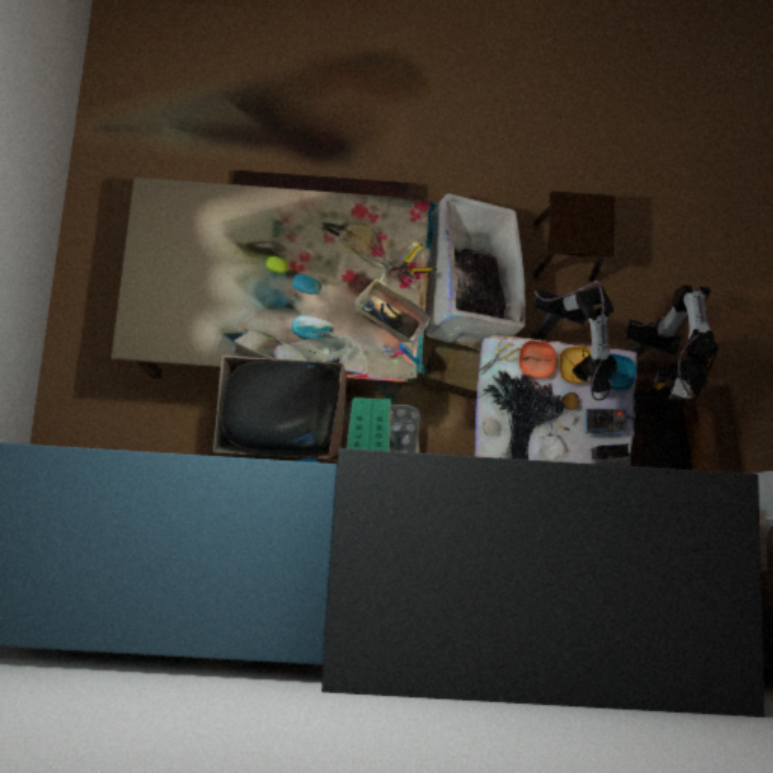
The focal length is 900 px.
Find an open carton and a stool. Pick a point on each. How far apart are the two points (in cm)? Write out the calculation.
Open carton: pixel (414, 317), depth ≈ 349.9 cm
Stool: pixel (595, 233), depth ≈ 381.4 cm
Gap in the image plane ≈ 87.1 cm
Depth gap = 381.4 − 349.9 = 31.5 cm
Total distance = √(gap in the image plane² + depth gap²) = √(87.1² + 31.5²) = 92.6 cm
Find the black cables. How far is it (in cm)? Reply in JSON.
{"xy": [470, 269], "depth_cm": 381.7}
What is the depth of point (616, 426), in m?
3.420
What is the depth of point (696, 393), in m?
3.111
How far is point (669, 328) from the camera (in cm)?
331.8
